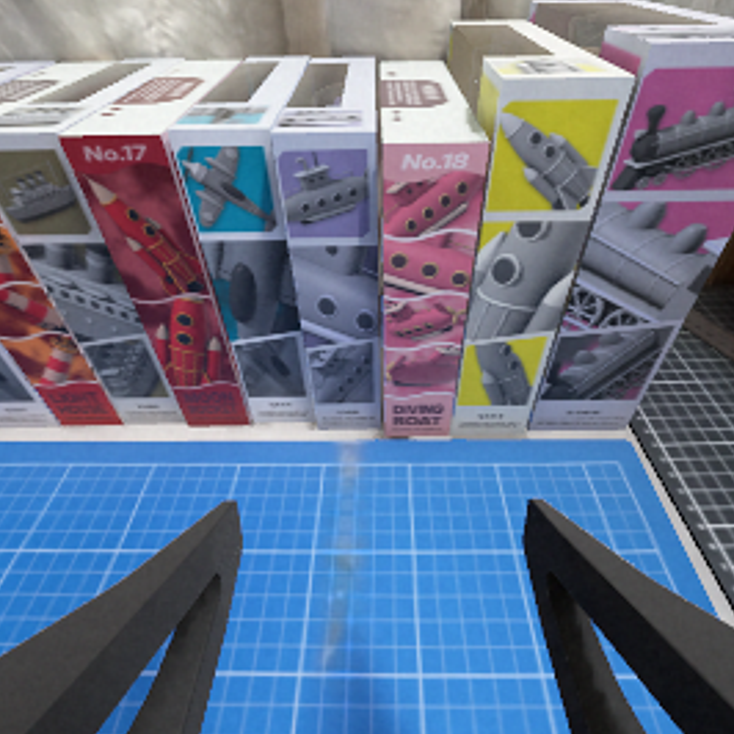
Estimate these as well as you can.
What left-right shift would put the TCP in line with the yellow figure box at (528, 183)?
Right by 0.059 m.
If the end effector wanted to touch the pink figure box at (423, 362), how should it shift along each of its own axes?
Right by 0.024 m, down by 0.026 m, forward by 0.135 m.
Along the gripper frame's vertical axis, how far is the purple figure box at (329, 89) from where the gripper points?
Up by 0.106 m.
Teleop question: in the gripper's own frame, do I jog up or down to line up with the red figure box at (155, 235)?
Up.
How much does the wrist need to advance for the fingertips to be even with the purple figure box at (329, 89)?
0.169 m.
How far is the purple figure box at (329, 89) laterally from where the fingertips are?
Left by 0.024 m.
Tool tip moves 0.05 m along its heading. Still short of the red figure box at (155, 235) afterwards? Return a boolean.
True
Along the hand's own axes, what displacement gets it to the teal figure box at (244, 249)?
Left by 0.063 m, up by 0.036 m, forward by 0.128 m.
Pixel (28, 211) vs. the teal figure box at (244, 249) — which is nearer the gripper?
The teal figure box at (244, 249).
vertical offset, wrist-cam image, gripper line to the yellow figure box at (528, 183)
Up by 0.067 m.
